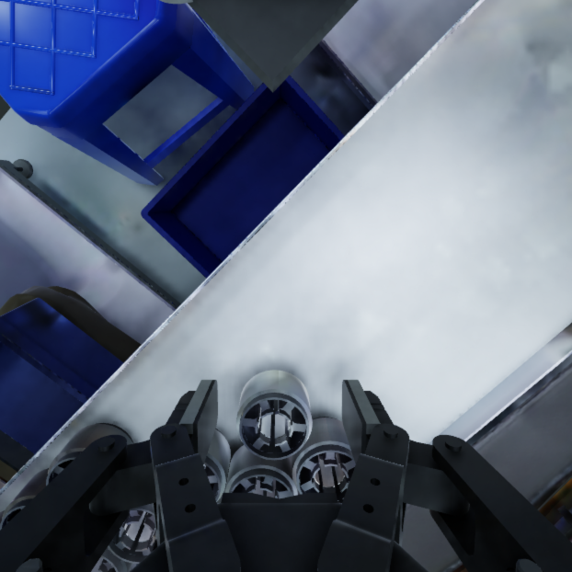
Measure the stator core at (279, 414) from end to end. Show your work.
Real span ≈ 3.5 cm
Edges: (237, 414), (311, 414)
Span in pixels = 311 − 237 = 74 px
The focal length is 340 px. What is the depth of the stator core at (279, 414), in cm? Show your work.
Distance from the camera = focal length × real span / span in pixels = 340 × 3.5 / 74 = 16.1 cm
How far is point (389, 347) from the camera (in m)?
0.18
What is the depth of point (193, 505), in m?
0.08
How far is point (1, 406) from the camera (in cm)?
76.4
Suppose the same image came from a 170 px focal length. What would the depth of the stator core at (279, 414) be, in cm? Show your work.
Distance from the camera = focal length × real span / span in pixels = 170 × 3.5 / 74 = 8.0 cm
